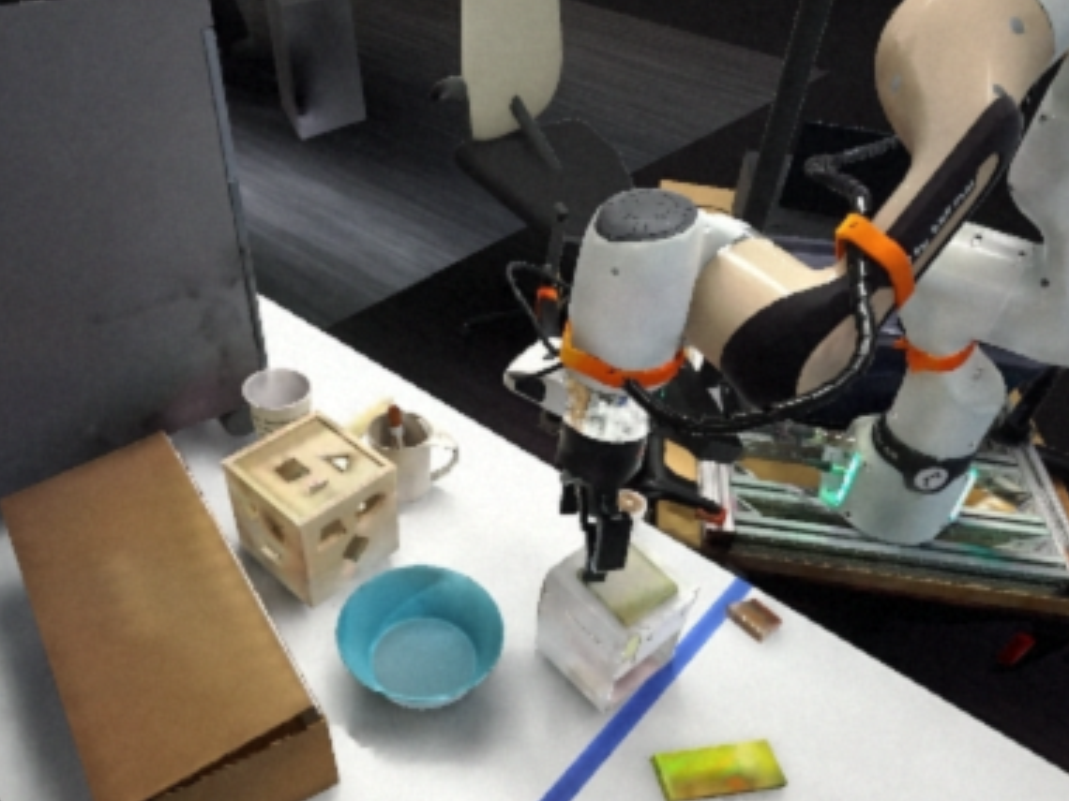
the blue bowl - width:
16.5 centimeters.
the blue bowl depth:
96.6 centimeters.
